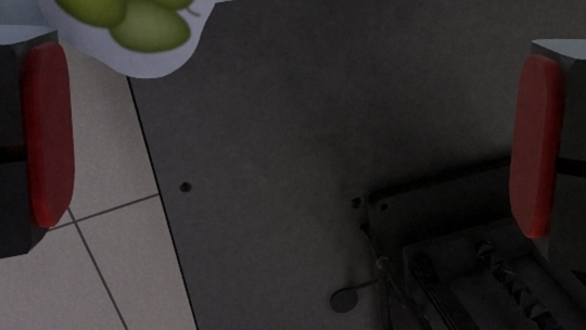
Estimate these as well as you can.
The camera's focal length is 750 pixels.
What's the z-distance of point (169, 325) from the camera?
around 119.0cm
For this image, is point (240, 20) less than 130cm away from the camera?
yes
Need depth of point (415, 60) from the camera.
around 61.0cm
